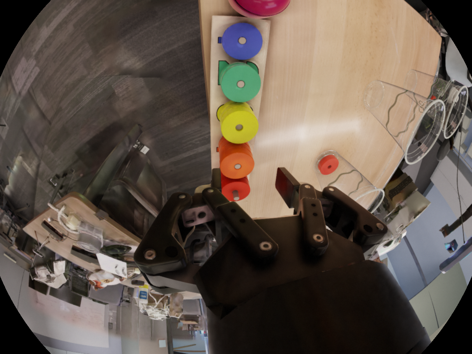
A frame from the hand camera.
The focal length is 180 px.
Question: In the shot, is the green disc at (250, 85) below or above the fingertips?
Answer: In the shot, the green disc at (250, 85) is above the fingertips.

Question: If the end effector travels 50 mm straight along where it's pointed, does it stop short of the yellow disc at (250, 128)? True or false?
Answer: False

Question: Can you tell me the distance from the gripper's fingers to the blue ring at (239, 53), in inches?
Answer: Close to 4.6 in.

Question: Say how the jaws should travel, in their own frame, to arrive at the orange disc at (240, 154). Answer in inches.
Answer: Shift 0.2 in to the left, 0.6 in up and 0.7 in forward.

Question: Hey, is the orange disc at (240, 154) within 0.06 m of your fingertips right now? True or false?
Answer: True

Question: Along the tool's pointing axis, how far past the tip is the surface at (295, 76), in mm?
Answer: 49 mm or so.

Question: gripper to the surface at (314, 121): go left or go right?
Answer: Right.

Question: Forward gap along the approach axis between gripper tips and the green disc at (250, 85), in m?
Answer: That'd be 0.019 m.

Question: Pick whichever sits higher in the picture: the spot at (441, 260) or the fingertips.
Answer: The fingertips are higher in the picture.

